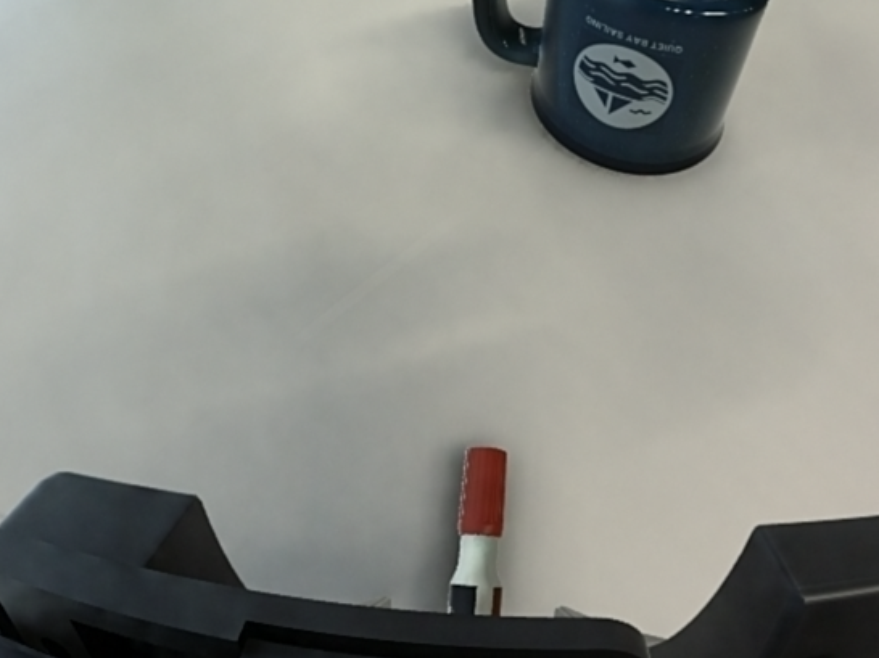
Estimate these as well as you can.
Find the distance between the marker located at (x=474, y=578) and the camera.
a) 18.5 cm b) 4.5 cm c) 2.2 cm d) 9.1 cm
-> a)
Would lining up on the dark blue mug located at (x=636, y=34) mean heading right?
a) No b) Yes
-> b)
What about the surface at (x=548, y=581), within 11 cm of the jaw tips?
a) Yes b) No
-> a)
Is the separation between the surface at (x=379, y=47) and the tool tip below 20 cm?
a) No b) Yes
-> a)
